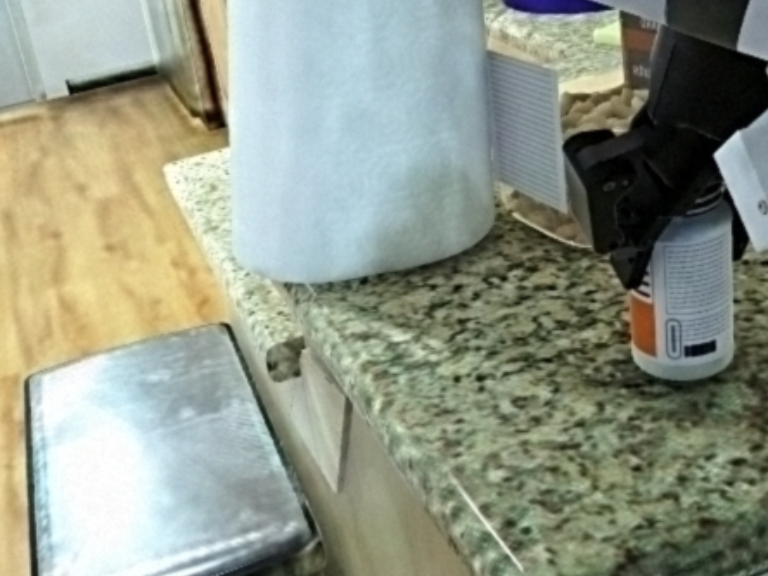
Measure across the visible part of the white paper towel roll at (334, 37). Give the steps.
Actual size ≈ 16.1 cm
Edge pixels: (228, 41), (485, 33)
Apparent size = √((485 - 228)² + (41 - 33)²) = 257 px
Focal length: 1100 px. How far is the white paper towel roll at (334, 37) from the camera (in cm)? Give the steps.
Depth = focal length × actual size / apparent size = 1100 × 16.1 / 257 = 68.9 cm
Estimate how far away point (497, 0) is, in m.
1.770
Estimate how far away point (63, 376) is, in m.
1.296
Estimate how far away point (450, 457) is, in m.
0.525
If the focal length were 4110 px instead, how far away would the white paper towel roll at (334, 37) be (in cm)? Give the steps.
Depth = focal length × actual size / apparent size = 4110 × 16.1 / 257 = 257.5 cm
